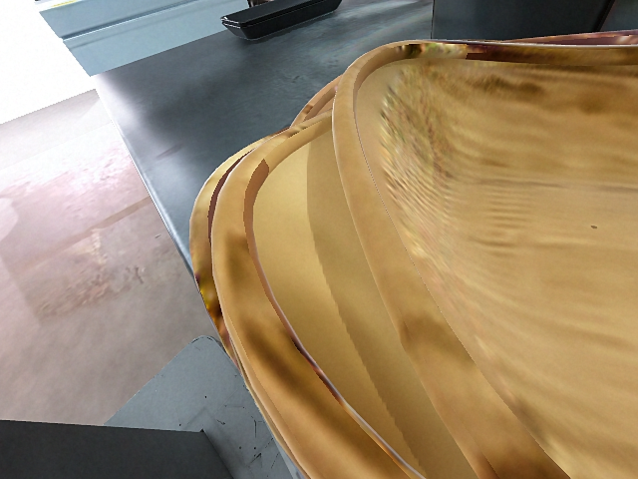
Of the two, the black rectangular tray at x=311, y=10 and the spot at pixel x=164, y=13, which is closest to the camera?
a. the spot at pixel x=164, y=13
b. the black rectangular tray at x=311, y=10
b. the black rectangular tray at x=311, y=10
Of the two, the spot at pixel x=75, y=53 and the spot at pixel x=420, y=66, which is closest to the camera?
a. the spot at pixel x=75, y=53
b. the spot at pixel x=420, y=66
b. the spot at pixel x=420, y=66
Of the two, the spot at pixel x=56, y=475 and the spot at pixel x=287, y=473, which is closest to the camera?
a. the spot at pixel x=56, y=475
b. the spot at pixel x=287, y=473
a. the spot at pixel x=56, y=475
